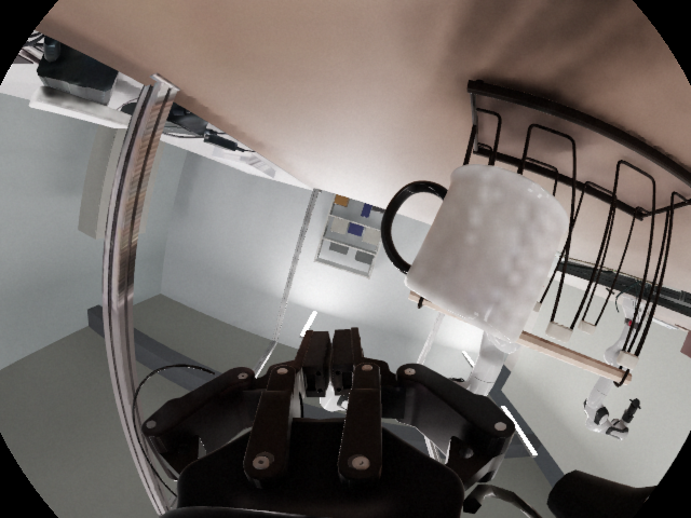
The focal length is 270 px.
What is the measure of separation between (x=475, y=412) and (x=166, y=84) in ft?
1.53

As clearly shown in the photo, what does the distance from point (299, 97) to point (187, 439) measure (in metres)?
0.34

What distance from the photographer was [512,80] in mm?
127

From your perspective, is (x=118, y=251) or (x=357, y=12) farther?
(x=118, y=251)

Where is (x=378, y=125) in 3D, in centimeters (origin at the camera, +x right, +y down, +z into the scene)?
(4.3, -17.4, 31.6)

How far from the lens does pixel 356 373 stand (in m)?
0.11

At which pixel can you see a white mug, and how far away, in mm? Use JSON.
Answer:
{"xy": [503, 280], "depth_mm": 118}

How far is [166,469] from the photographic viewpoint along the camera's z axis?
6.1 cm

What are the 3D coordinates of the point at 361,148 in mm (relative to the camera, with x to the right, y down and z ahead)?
(28, -201, 456)

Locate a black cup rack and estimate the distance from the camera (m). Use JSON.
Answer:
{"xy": [582, 144], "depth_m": 0.142}

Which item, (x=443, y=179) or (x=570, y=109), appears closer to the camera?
(x=570, y=109)

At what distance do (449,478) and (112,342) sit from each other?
52.0cm

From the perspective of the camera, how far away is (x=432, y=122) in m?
0.25

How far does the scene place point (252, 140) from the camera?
2.033 ft

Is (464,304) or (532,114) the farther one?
(532,114)

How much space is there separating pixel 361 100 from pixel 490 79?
152 millimetres

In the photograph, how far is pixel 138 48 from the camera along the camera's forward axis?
0.16 meters

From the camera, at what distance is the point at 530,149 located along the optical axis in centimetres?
20.3

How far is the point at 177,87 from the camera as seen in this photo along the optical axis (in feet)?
0.93
